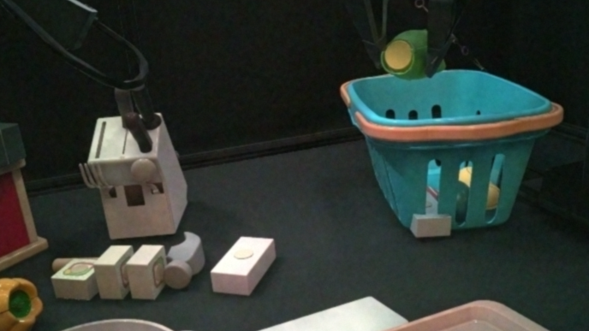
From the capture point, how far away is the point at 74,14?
0.307 m

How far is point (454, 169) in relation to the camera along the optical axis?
54.1cm

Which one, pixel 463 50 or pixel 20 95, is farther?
pixel 463 50

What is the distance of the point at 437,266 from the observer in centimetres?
52.1

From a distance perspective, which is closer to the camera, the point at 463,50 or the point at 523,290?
the point at 523,290

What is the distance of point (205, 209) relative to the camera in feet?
2.290

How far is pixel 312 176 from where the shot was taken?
77.8 cm

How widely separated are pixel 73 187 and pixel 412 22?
23.10 inches

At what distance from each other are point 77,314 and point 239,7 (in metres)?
0.508

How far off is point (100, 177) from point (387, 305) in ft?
1.022

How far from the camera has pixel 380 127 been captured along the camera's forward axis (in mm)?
517

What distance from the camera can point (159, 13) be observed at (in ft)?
2.612

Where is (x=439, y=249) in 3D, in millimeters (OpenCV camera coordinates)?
(143, 82, 552)

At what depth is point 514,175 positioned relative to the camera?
1.811 feet

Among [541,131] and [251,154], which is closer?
[541,131]

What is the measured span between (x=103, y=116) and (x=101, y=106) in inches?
0.60

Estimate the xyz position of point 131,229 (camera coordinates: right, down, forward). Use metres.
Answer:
(-0.180, 0.071, 0.618)

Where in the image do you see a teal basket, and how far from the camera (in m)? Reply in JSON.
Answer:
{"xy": [393, 162], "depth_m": 0.551}

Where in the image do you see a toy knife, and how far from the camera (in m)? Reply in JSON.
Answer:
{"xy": [143, 135], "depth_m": 0.553}
